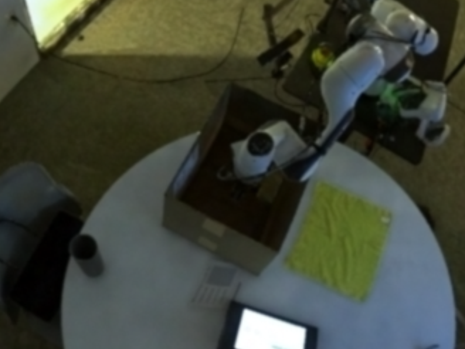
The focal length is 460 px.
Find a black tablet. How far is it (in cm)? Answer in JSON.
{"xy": [241, 328], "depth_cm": 130.5}
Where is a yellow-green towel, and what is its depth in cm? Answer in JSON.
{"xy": [348, 256], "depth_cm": 148.4}
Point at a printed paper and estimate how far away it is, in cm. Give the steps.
Location: (223, 285)
Opposite edges: (199, 280), (236, 297)
Span in pixels = √((236 - 199)² + (297 - 280)²) = 41 px
Actual span ≈ 12.9 cm
Depth = focal length · actual span / span in pixels = 460 · 12.9 / 41 = 144.7 cm
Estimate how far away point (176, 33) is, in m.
2.78
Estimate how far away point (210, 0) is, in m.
2.94
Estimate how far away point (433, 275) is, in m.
1.48
